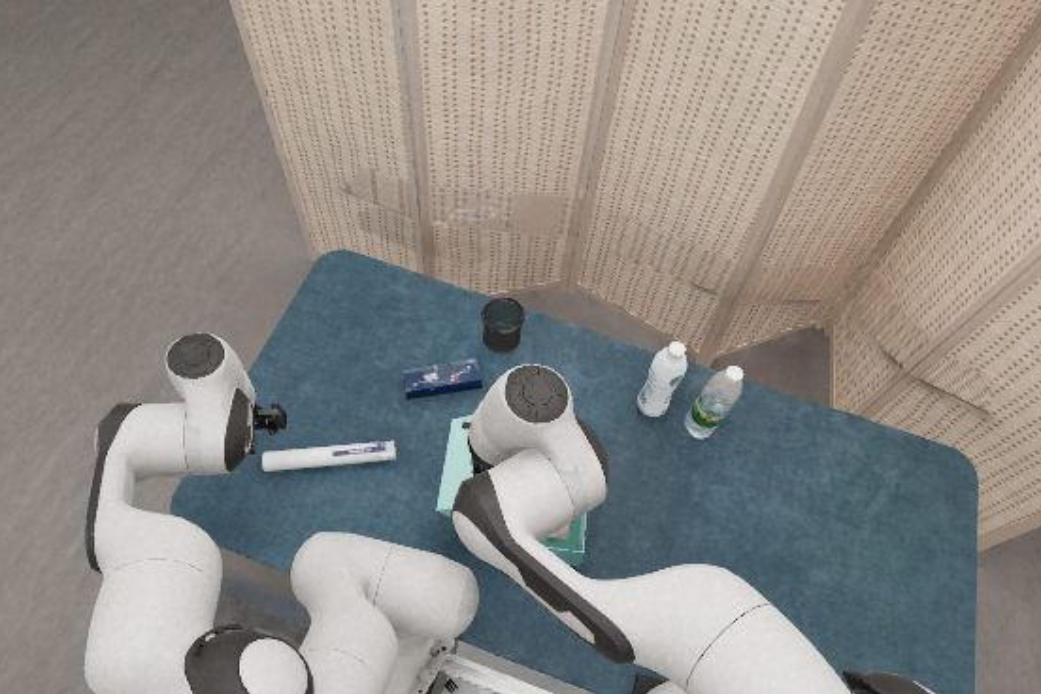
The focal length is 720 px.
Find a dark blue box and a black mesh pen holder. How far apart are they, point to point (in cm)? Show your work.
Dark blue box: at (453, 372), depth: about 148.8 cm
Black mesh pen holder: at (498, 325), depth: about 159.3 cm
Offset in the image plane: about 13.9 cm
Depth offset = 159.3 - 148.8 = 10.5 cm
Distance = sqrt(offset in the image plane^2 + depth offset^2) = sqrt(13.9^2 + 10.5^2) = 17.4 cm
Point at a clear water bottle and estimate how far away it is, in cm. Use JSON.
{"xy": [725, 396], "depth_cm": 132.8}
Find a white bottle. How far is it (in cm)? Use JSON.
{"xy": [672, 368], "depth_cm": 133.9}
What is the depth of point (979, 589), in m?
2.139
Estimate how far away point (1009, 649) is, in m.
2.059
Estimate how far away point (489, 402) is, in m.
0.786
